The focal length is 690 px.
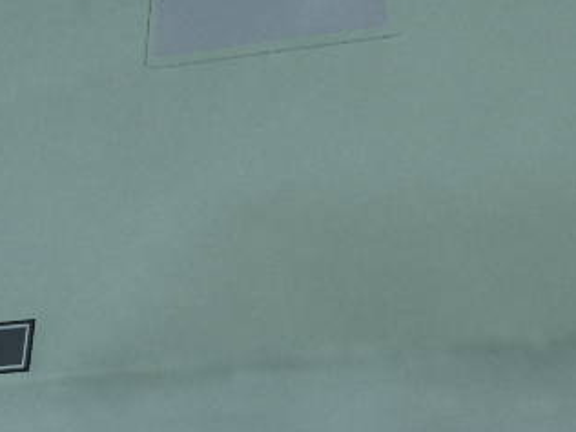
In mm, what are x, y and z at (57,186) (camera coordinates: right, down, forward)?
(-47, -6, 140)

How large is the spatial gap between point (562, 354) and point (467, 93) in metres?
0.054

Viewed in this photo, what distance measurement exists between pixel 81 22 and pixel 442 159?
93mm

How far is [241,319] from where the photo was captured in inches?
4.71

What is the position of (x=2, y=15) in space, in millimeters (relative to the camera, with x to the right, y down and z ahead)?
(-71, -50, 173)

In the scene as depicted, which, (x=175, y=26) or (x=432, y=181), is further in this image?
(x=175, y=26)

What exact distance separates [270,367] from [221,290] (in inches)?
0.65

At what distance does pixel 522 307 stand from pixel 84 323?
0.075m

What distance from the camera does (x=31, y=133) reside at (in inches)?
5.86

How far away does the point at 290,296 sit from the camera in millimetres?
121

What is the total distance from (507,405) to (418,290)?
0.031 m

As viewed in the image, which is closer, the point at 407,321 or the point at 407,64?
the point at 407,321

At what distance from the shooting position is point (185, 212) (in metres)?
0.133

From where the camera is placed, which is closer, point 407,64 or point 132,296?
point 132,296

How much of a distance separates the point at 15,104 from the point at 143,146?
0.114 feet

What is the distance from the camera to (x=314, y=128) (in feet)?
0.460

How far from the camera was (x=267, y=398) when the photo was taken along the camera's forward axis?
0.125 m

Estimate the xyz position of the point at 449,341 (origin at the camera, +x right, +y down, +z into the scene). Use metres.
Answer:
(0.026, 0.021, 0.114)

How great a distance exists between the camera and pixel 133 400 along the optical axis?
0.407ft

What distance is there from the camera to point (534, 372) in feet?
0.394

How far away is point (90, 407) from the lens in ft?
0.412
